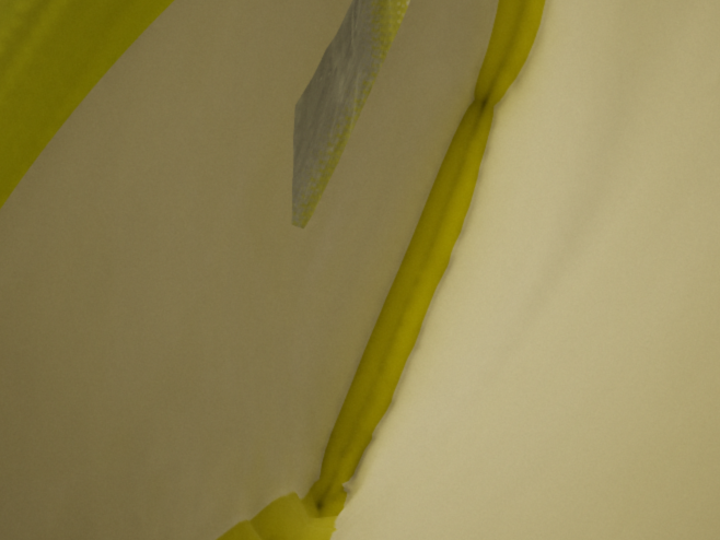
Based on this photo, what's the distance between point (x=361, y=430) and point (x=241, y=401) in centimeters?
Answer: 32.5 cm
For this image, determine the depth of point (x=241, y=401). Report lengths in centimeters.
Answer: 21.9 cm
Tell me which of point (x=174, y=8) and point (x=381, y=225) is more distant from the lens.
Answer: point (x=381, y=225)
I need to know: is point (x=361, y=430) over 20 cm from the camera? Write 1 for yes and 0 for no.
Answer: 1
